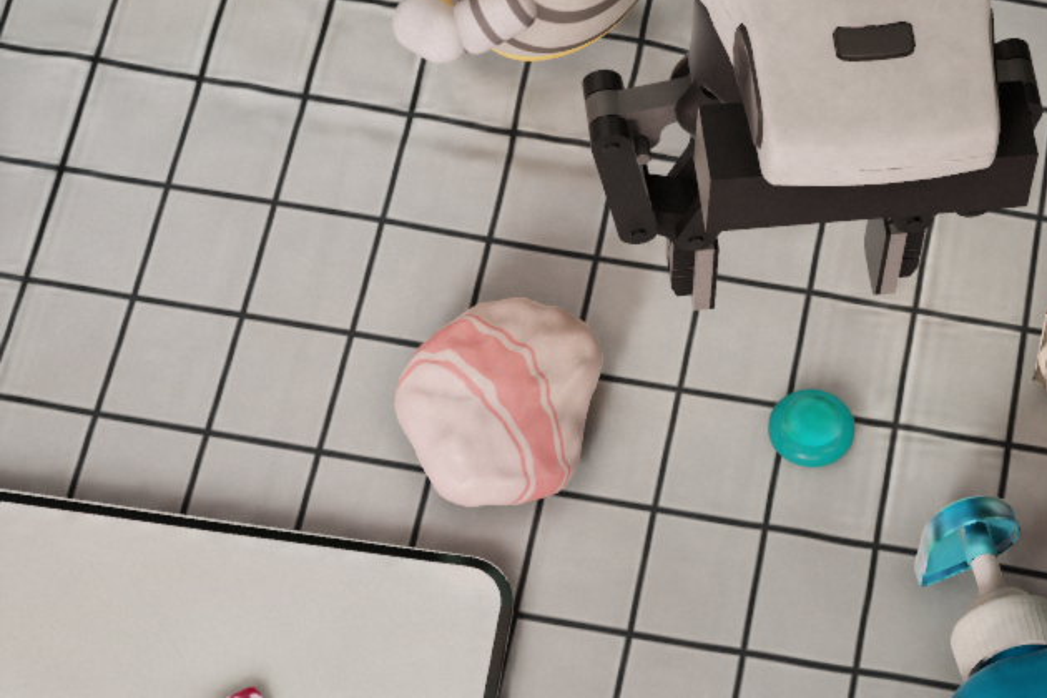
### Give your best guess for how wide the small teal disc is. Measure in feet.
0.1 ft.

